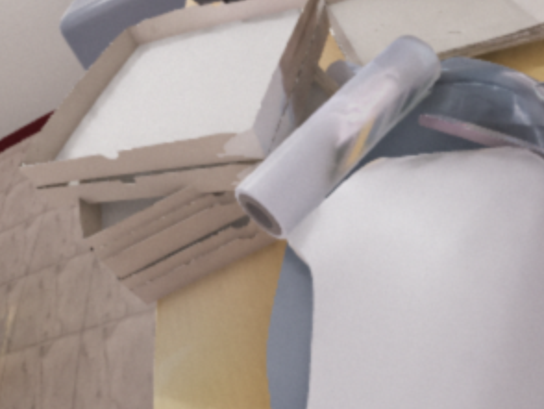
Input: What's the range from the camera to the spot at (x=530, y=189)?
Output: Approximately 302 millimetres
Input: Does the spot at (x=243, y=110) lie beyond 1000 millimetres of the camera? Return a boolean.
Output: False
Input: Guess how far the stacked tray located at (x=198, y=67) is from the lens.
Output: Approximately 665 millimetres
